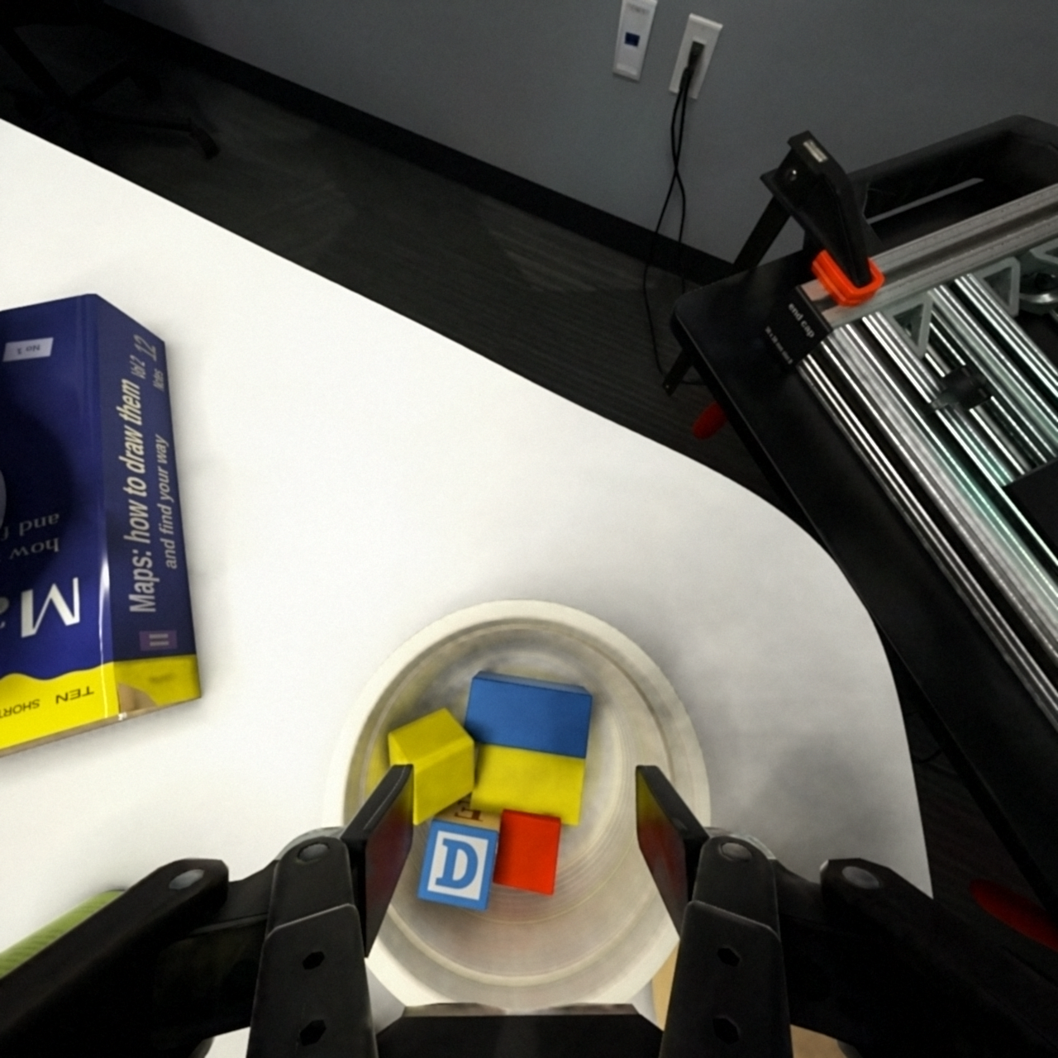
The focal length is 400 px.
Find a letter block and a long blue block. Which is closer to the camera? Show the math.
Letter block: at (445, 859), depth ≈ 16.5 cm
Long blue block: at (564, 727), depth ≈ 18.9 cm
Compare the depths: 16.5 < 18.9
Closer: letter block
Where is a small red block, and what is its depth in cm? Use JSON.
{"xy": [534, 836], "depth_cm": 17.7}
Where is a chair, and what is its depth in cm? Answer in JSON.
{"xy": [73, 6], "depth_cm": 100.4}
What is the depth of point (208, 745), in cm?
21.7
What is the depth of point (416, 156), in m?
1.341
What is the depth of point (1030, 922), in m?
0.312
